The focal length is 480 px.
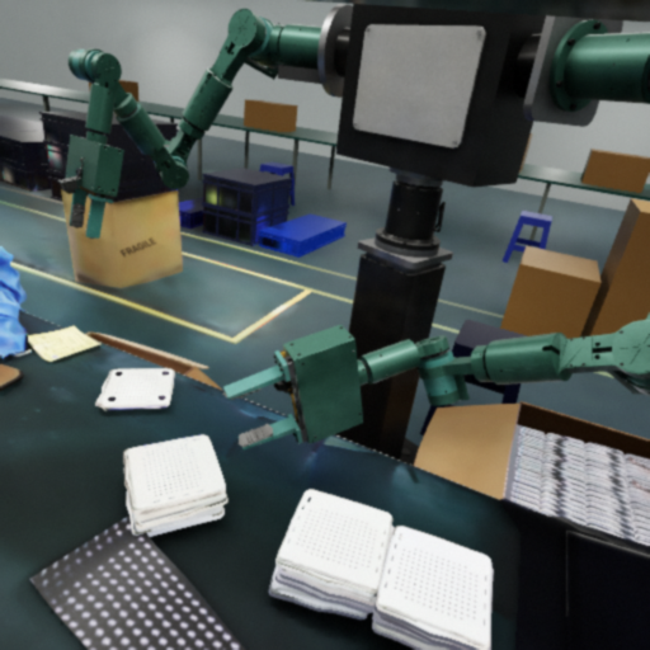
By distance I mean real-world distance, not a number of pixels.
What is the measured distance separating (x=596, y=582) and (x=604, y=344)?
324 mm

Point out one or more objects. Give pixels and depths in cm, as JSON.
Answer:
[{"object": "white tray", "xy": [301, 563], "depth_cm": 53.1}, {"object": "cardboard carton", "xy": [489, 433], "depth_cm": 118.7}]

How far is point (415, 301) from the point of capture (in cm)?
99.2

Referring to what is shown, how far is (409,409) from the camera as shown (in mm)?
1178

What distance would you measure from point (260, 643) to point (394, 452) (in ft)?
2.40

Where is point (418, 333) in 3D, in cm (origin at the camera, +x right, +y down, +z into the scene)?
(20.4, 1.8, 105.5)

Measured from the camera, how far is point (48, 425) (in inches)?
31.11

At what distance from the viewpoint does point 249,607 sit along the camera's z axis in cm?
55.8

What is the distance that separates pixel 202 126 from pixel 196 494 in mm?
825

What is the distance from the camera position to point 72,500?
2.175ft

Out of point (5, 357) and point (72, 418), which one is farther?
point (5, 357)

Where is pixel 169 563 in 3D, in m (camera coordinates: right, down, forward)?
(-0.188, 0.287, 0.581)

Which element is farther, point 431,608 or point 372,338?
point 372,338

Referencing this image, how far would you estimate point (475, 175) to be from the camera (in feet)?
2.59

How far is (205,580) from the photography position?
1.906 ft

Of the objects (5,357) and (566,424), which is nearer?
(5,357)

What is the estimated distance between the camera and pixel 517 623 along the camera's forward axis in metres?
0.57

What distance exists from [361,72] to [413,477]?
28.64 inches
